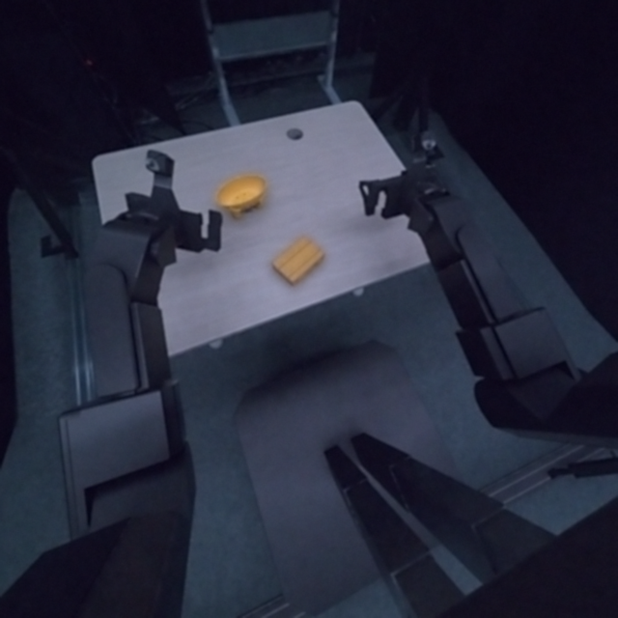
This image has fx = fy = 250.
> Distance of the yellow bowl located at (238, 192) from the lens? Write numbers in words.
Six hundred eleven millimetres
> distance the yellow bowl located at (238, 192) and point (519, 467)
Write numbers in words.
One thousand four hundred sixty-three millimetres
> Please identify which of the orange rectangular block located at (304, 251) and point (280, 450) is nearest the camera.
The orange rectangular block located at (304, 251)
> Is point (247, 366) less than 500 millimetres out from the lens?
No
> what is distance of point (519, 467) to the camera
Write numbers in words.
One thousand seventeen millimetres
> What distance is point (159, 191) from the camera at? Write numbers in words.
Three hundred fifty-nine millimetres
